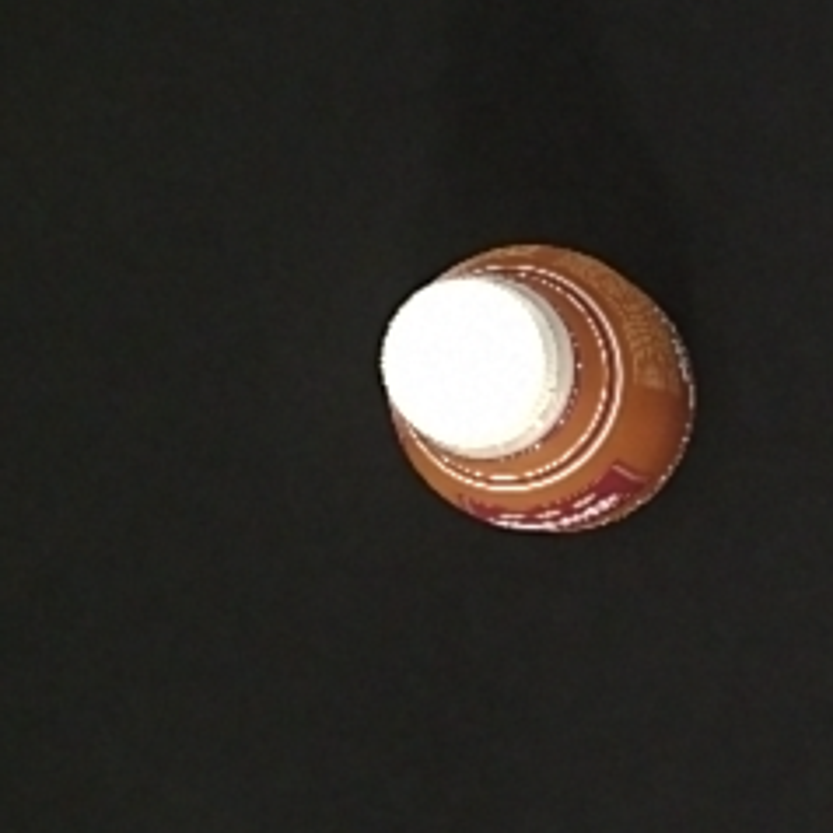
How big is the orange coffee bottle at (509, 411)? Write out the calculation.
Physical span ≈ 6.3 cm
Edges: (418, 472), (661, 310)
Span in the image = √((661 − 418)² + (472 − 310)²) = 292 px
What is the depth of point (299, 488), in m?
1.665
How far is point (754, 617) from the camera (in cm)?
165.8
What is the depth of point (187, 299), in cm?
166.9
